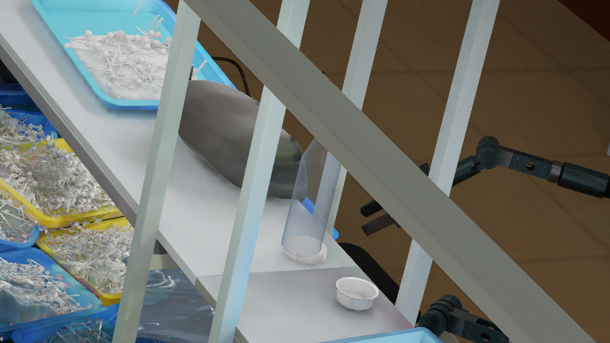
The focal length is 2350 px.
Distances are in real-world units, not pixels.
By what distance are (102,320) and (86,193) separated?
0.439m

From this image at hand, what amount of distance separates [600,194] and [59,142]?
1.127 m

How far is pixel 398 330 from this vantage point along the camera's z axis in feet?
11.948

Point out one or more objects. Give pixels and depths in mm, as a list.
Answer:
- clear bottle (314, 210): 3805 mm
- white bowl (363, 294): 3789 mm
- shelf post (447, 171): 3675 mm

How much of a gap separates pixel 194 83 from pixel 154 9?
62.5 centimetres

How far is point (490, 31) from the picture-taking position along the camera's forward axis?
357.8 centimetres

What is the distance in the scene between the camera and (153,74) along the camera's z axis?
429.9 centimetres

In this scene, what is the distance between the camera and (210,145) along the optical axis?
157.87 inches

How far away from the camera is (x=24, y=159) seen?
4.752m

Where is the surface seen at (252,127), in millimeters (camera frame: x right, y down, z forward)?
(-90, -75, 4000)

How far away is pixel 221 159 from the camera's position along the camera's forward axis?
400.8 cm

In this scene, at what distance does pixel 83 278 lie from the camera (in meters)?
4.487

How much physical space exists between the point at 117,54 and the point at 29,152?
513mm

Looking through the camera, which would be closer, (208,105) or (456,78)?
(456,78)

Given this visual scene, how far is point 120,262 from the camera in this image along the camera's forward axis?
4.555 m

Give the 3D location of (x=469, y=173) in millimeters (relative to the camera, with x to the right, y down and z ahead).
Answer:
(337, 4, 4834)

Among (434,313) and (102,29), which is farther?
(102,29)

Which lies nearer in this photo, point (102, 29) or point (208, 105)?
point (208, 105)
